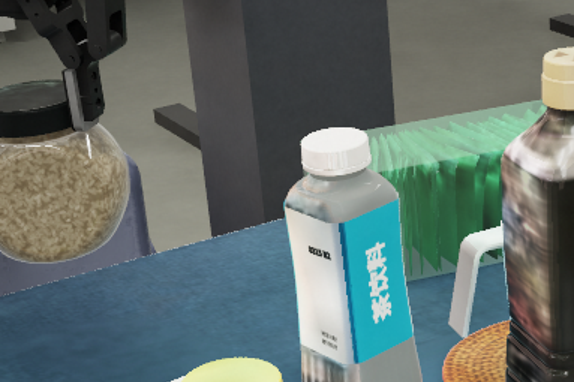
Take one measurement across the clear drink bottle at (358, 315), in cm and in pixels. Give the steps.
Real size ≈ 6.7 cm
Edge pixels: (298, 322), (410, 310)
Size in pixels = √((410 − 298)² + (322 − 310)²) = 113 px
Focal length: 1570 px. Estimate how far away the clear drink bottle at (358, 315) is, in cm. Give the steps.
Distance from the camera = focal length × real size / size in pixels = 1570 × 6.7 / 113 = 93.1 cm
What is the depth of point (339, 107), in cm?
142.2
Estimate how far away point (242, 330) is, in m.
1.129
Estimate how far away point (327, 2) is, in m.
1.381
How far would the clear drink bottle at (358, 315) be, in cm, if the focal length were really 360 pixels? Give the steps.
Distance from the camera = focal length × real size / size in pixels = 360 × 6.7 / 113 = 21.3 cm
